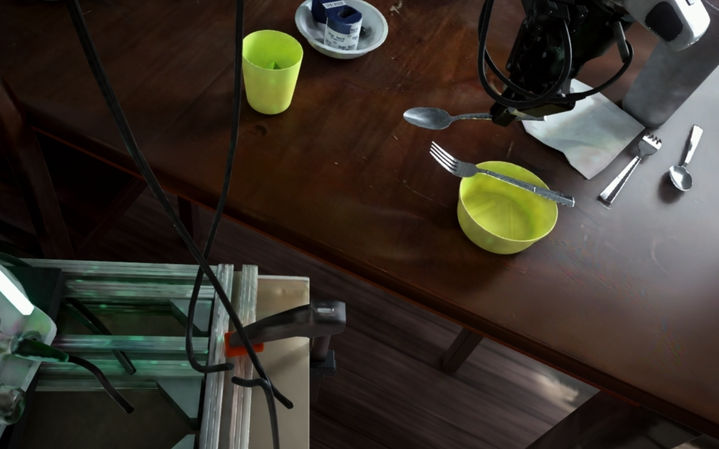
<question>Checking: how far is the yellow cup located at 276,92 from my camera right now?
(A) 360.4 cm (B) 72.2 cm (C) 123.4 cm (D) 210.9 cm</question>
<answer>B</answer>
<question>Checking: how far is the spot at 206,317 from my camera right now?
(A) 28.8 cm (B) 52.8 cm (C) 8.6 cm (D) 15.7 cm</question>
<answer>B</answer>
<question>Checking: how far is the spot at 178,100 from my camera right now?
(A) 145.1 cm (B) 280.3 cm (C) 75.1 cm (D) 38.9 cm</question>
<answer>C</answer>
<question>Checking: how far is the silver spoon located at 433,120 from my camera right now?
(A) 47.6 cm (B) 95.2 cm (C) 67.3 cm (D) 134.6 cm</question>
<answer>C</answer>
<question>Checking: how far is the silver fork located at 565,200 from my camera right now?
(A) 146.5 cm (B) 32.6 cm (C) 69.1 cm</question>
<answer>C</answer>
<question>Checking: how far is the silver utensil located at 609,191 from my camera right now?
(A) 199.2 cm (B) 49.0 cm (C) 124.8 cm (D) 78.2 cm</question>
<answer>D</answer>
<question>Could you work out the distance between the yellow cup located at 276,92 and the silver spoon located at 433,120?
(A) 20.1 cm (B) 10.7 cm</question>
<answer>A</answer>
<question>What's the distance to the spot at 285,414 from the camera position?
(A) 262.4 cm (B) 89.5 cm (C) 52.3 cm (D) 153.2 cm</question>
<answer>C</answer>
